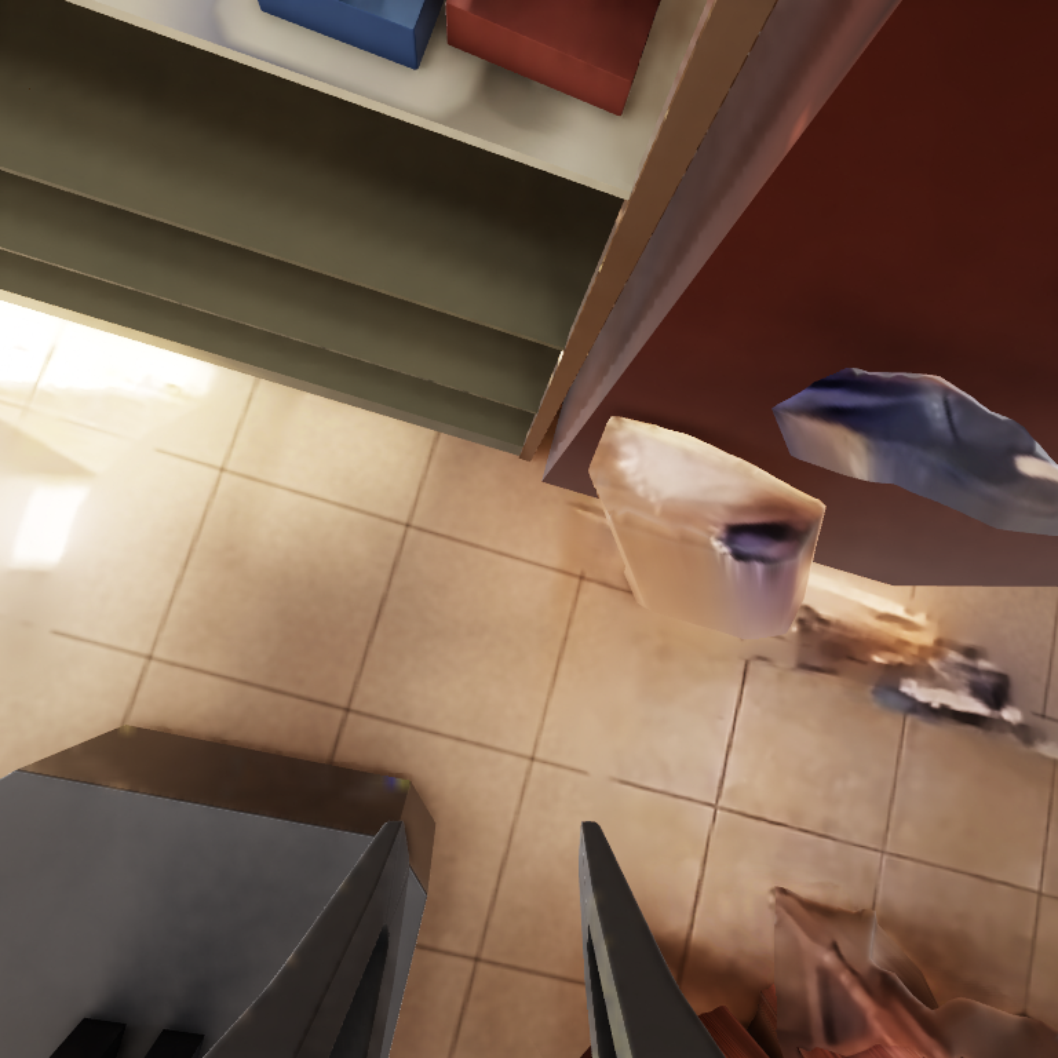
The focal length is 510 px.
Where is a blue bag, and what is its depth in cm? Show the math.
Location: (978, 477)
Edges: (908, 490), (946, 381)
Apparent span = sqrt((946 - 908)**2 + (490 - 381)**2) = 115 px
Physical span ~ 7.5 cm
Depth = focal length * physical span / apparent span = 510 * 7.5 / 115 = 33.3 cm
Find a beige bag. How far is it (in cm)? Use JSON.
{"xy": [689, 550], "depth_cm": 55.4}
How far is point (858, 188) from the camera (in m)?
0.248
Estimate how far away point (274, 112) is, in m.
0.538
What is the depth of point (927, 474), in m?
0.332
